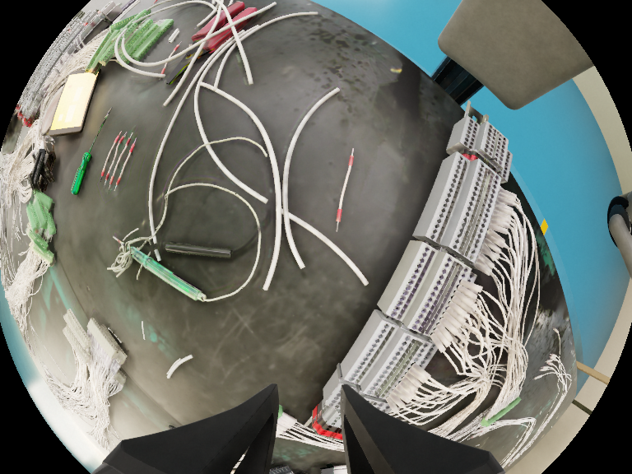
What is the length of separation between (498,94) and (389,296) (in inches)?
13.46

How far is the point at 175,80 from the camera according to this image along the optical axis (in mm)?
202

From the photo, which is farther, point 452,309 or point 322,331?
point 322,331

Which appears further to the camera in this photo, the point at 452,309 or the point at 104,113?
the point at 104,113

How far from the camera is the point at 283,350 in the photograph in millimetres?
211

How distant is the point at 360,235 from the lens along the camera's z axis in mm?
208

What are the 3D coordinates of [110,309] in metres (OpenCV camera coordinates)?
(-0.285, 0.101, 0.209)

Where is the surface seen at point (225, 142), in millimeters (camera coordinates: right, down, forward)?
(-93, -97, 205)

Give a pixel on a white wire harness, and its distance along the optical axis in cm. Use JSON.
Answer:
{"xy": [95, 332], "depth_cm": 17.7}

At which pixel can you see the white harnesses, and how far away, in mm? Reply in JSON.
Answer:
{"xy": [112, 370], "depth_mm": 181}

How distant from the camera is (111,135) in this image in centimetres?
20.3

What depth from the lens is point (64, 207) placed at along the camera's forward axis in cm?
20.5

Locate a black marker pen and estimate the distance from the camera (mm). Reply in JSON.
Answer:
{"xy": [198, 251], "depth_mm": 198}

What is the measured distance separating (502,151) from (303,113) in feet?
0.677

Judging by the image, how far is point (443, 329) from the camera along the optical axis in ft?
0.499

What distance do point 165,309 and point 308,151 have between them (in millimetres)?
233

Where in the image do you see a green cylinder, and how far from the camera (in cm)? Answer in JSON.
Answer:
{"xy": [155, 267], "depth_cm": 19.5}

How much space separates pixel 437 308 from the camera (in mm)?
161

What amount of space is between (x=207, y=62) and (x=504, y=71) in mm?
391

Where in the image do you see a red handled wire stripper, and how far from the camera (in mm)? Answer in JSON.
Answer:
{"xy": [212, 47], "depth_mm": 191}

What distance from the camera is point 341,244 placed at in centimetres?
20.8
